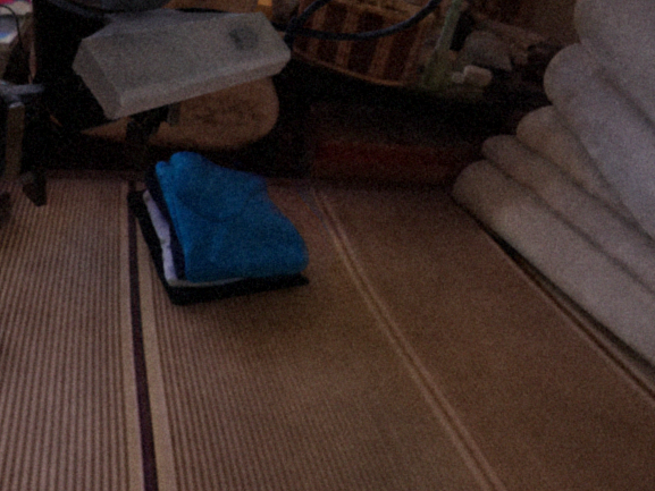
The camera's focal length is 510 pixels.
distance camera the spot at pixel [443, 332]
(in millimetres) The spot at pixel [443, 332] has a depth from the camera of 842 mm.
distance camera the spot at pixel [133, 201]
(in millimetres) The spot at pixel [133, 201] has a depth from the camera of 907 mm.
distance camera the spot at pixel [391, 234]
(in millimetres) The spot at pixel [391, 234] has a depth from the camera of 1063 mm.
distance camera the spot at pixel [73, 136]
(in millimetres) The spot at pixel [73, 136] has a depth from the camera of 341 mm.
